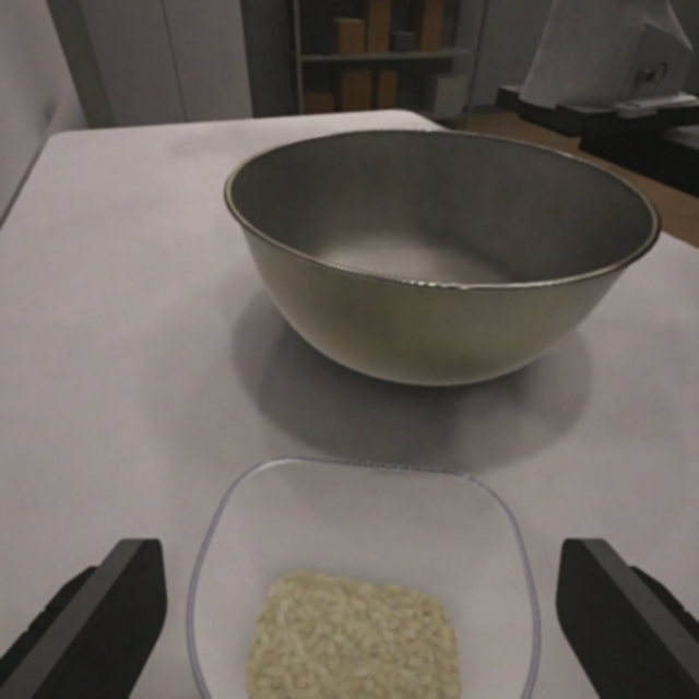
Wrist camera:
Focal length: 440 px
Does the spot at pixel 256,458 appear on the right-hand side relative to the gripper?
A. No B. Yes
A
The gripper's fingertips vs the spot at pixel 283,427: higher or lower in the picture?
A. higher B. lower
B
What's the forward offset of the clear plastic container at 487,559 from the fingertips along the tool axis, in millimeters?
10 mm
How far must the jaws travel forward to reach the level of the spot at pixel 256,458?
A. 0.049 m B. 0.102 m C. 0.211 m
B
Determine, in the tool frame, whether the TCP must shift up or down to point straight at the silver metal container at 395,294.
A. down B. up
B
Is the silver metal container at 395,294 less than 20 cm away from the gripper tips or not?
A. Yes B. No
A
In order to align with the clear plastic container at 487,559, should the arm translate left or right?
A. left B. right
B
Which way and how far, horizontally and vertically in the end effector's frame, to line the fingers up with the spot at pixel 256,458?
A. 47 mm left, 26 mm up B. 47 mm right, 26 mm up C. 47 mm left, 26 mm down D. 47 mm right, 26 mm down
C
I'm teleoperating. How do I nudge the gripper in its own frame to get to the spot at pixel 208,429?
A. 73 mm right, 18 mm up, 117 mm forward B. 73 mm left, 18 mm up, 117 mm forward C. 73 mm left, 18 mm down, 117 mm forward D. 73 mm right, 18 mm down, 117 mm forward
C
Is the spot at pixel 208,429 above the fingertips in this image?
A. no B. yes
B
